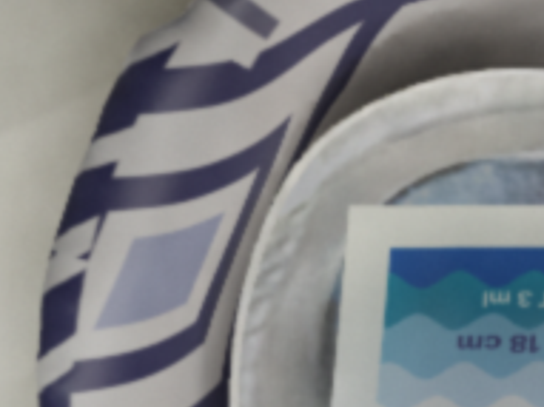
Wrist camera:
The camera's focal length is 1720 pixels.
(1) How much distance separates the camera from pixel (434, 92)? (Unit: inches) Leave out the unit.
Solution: 8.9
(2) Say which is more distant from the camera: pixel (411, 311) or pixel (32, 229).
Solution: pixel (32, 229)
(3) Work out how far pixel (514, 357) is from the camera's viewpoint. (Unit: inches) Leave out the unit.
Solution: 8.2
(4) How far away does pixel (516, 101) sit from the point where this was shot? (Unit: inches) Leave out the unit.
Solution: 8.9
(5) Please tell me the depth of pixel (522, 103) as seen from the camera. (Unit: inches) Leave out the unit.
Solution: 8.9
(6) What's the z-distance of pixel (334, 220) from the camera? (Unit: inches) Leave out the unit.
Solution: 9.0
